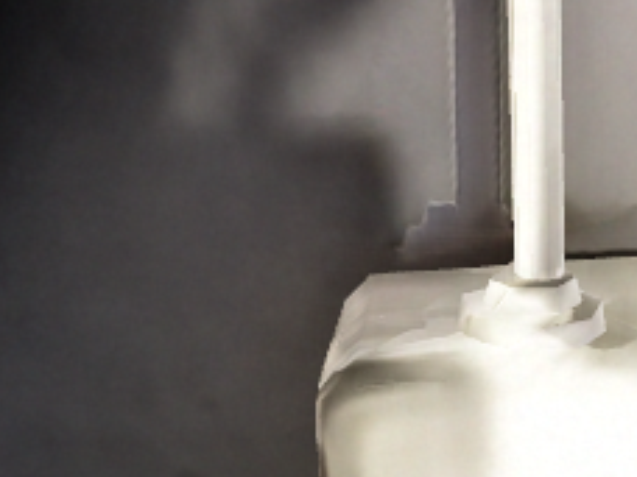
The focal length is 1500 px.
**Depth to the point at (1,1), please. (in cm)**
It's 19.2 centimeters away.

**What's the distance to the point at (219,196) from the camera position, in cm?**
Around 19.9 centimeters.

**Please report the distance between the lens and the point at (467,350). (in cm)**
16.6 centimeters from the camera.

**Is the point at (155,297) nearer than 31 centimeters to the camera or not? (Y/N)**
Y

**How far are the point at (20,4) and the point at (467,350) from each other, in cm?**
It comes to 7.2 centimeters.

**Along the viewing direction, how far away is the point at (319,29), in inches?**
It's 7.4 inches away.

